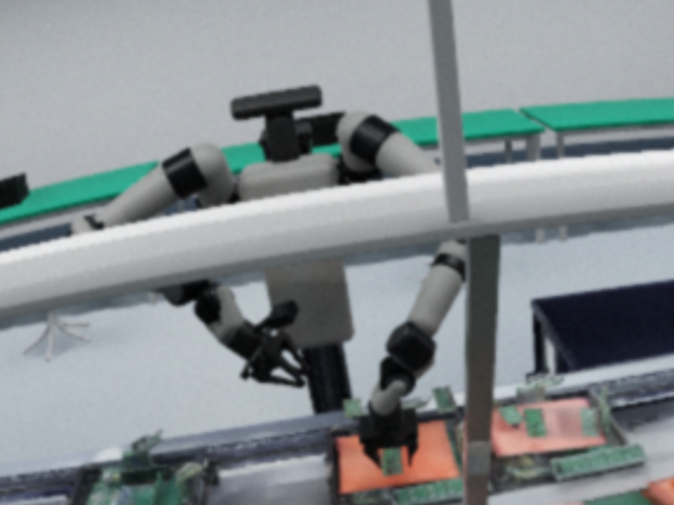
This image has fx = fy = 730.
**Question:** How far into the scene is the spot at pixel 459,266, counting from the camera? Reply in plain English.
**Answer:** It's about 119 centimeters away.

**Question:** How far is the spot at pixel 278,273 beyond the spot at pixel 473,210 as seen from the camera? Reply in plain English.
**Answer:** 71 centimeters, approximately.

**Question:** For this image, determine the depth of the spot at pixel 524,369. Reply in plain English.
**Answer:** Maybe 285 centimeters.

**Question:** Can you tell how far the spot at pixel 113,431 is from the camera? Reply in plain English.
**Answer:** Looks like 291 centimeters.

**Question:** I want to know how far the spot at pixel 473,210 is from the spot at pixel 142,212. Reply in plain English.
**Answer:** I'd say 77 centimeters.

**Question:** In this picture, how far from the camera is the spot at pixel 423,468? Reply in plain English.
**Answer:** Roughly 125 centimeters.

